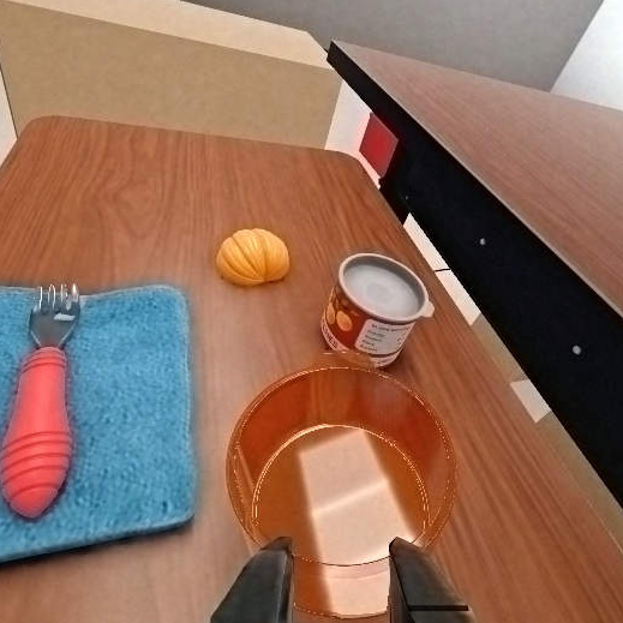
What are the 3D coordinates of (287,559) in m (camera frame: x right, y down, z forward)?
(-0.006, 0.067, 0.119)

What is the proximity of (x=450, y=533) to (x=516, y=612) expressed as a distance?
1.62 inches

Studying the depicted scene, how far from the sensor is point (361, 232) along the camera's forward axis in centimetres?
40.6

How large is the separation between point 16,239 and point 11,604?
0.227 m

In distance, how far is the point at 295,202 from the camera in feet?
1.363

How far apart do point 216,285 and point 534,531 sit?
259 mm

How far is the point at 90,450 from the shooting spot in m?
0.201

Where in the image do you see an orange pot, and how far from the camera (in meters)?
(377, 450), 0.198 meters

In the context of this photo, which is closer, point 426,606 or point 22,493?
point 426,606

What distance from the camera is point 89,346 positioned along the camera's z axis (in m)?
0.236

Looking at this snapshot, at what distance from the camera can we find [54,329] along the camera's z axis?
9.24 inches

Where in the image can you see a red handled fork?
(37,467)

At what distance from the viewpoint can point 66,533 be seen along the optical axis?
0.180m

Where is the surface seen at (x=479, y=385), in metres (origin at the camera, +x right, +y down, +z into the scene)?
(0.128, 0.053, 0.301)

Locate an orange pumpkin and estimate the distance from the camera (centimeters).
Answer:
[256,255], 30.3 centimeters

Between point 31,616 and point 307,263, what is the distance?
0.260m

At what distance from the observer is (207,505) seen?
209 millimetres

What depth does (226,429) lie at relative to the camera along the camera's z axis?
0.774 feet

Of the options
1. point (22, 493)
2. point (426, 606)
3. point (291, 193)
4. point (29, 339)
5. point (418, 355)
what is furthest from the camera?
point (291, 193)

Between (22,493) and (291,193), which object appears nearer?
(22,493)
